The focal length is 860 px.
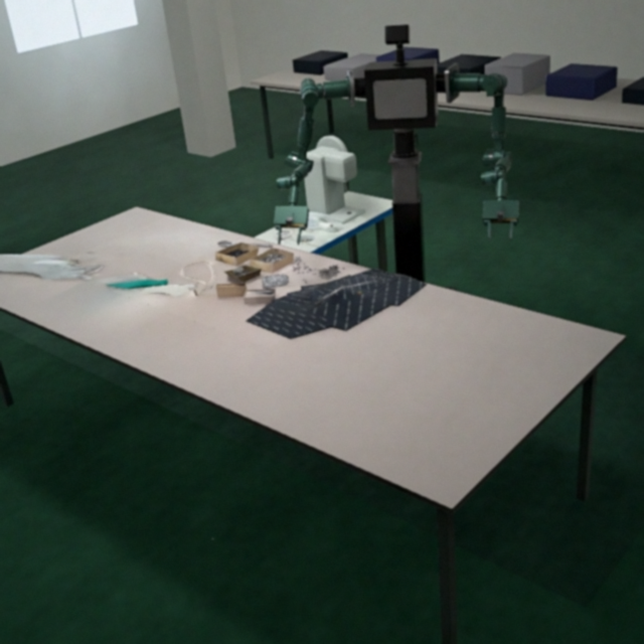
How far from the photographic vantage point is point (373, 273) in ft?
13.28

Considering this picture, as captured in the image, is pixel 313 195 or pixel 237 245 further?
pixel 313 195

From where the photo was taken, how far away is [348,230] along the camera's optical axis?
15.019ft

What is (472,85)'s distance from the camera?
387.3cm

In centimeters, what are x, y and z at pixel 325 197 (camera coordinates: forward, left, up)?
(469.3, -1.9, 67.9)

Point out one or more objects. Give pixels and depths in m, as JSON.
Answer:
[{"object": "white machine", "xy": [334, 207], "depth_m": 4.766}, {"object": "brown box", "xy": [260, 265], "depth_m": 4.187}]

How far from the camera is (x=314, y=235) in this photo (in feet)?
14.96

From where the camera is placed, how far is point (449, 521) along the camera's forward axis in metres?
2.70

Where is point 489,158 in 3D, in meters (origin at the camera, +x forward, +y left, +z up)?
(4.004, -0.781, 0.762)

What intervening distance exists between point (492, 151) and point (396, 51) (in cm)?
63.8

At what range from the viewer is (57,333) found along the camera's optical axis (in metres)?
3.82

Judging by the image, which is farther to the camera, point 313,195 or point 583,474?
point 313,195

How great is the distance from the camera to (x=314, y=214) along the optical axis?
15.401 feet

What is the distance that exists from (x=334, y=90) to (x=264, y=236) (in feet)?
3.10

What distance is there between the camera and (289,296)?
3.91 m

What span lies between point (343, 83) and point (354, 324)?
3.927 feet

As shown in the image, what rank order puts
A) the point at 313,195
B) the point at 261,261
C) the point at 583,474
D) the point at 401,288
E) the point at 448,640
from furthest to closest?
the point at 313,195
the point at 261,261
the point at 401,288
the point at 583,474
the point at 448,640

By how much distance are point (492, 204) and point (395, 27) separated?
2.973ft
